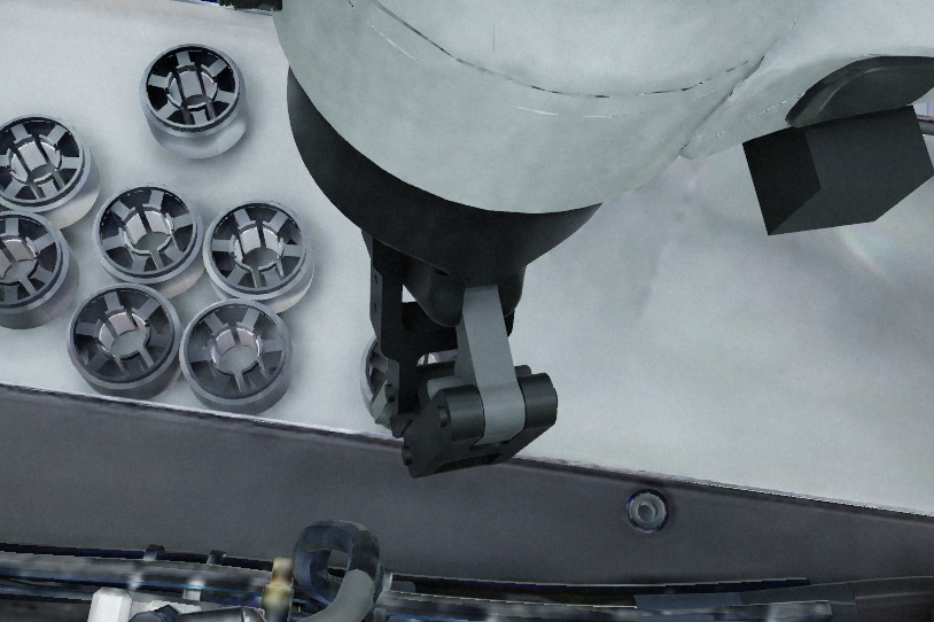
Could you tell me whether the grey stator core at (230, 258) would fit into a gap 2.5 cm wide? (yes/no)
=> No
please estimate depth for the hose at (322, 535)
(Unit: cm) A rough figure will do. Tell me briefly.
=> Looks like 32 cm.
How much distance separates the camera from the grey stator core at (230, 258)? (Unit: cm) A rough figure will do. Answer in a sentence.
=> It's roughly 45 cm from the lens.
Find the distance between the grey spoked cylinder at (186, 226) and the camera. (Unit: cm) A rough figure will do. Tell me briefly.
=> Roughly 44 cm from the viewpoint.
